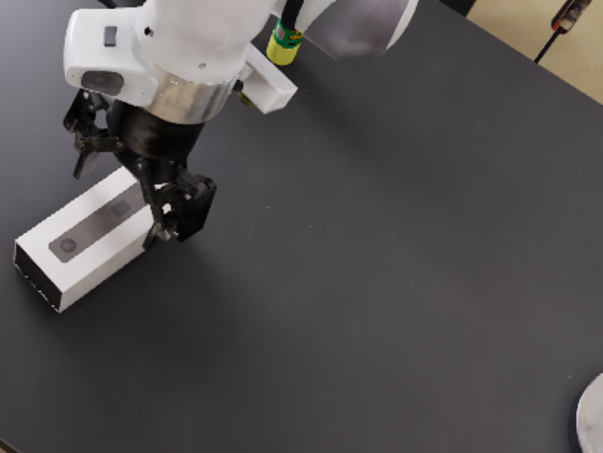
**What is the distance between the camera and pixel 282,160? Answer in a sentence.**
In camera coordinates, pixel 282,160 has a depth of 44.9 inches.

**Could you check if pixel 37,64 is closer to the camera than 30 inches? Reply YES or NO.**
NO

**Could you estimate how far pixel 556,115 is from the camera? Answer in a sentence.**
From the viewpoint of this photo, pixel 556,115 is 49.6 inches away.

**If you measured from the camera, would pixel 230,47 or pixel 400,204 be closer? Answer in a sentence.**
Checking pixel 230,47 against pixel 400,204, the one with less depth is pixel 230,47.

